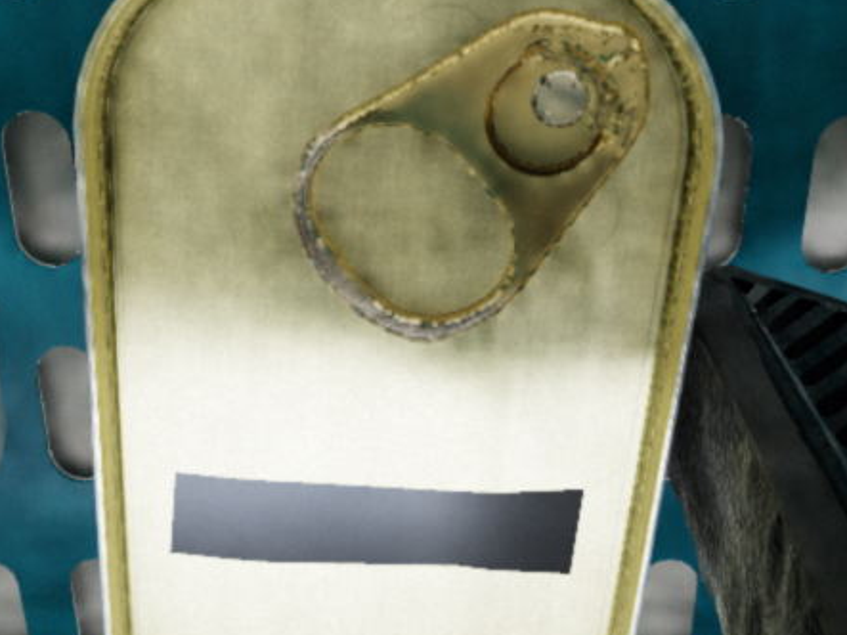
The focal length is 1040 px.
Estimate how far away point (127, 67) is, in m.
0.090
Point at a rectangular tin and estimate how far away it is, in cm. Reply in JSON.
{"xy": [312, 379], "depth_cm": 10.1}
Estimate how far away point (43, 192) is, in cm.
14.7
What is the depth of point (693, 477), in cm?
10.9
